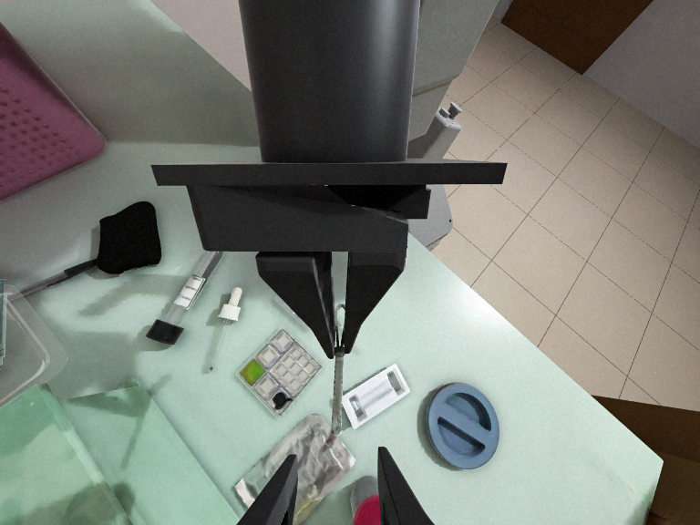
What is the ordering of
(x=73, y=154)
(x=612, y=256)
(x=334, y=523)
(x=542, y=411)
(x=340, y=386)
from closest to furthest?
(x=340, y=386), (x=334, y=523), (x=542, y=411), (x=73, y=154), (x=612, y=256)

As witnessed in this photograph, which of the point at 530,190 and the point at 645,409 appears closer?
the point at 645,409

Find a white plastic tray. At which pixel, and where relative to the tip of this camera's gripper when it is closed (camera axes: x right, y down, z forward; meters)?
(359, 410), offset (0.016, 0.103, 0.200)

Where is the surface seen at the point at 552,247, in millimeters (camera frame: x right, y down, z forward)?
(1141, -85, 1345)

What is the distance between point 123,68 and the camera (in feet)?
1.438

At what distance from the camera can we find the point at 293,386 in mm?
293

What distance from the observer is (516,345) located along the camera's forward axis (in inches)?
13.71

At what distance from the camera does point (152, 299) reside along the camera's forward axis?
0.308m

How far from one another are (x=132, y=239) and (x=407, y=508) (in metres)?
0.406

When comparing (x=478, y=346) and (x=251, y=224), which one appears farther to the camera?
(x=478, y=346)

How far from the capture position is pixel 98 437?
0.618ft

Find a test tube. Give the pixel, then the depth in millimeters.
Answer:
[178,309], 286 millimeters

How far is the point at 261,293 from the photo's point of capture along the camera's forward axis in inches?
12.92

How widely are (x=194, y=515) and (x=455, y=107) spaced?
2.877ft

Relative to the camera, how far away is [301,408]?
287 millimetres

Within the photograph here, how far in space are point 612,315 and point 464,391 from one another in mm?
1537

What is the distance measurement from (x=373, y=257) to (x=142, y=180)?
44.9cm

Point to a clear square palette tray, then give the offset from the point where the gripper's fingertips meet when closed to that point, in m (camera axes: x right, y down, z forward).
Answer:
(294, 370), offset (-0.064, 0.057, 0.206)

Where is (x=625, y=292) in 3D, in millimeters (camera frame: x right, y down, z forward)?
(1501, 161, 1302)

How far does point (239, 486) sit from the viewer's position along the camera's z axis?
0.825 ft
